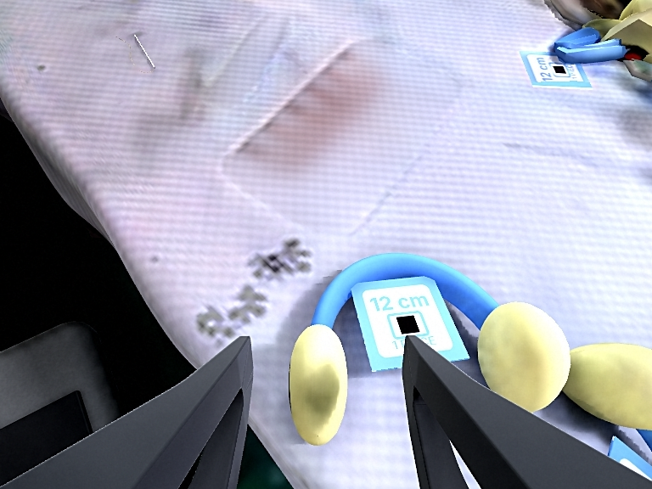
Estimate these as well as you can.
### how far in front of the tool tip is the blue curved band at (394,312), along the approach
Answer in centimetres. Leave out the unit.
6.2

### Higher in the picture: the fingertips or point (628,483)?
the fingertips

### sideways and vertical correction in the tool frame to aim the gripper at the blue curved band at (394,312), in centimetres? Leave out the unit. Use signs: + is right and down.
[3.0, 2.9]

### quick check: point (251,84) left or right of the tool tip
left

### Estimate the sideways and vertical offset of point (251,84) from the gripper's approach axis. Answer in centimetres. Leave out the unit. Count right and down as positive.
[-5.1, -5.5]

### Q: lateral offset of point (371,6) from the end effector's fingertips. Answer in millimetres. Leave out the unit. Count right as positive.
37

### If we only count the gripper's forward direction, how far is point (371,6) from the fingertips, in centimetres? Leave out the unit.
29.9

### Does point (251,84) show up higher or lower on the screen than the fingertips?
higher

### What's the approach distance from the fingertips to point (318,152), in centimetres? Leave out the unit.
16.4

